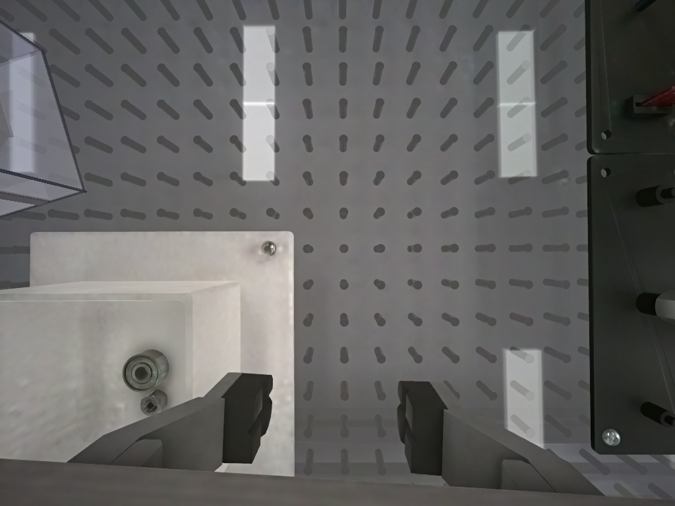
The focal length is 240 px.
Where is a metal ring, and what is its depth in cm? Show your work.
Pixel: (137, 366)
Endpoints: (137, 353), (154, 387)
Span in pixels = √((154 − 137)² + (387 − 353)²) = 38 px
True span ≈ 2.3 cm
Distance = focal length × true span ÷ span in pixels = 240 × 2.3 ÷ 38 = 14.5 cm
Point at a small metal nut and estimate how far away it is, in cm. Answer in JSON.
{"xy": [155, 396], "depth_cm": 15.0}
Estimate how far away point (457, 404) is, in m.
0.066
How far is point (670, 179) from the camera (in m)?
0.158
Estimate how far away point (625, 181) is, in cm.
15.8
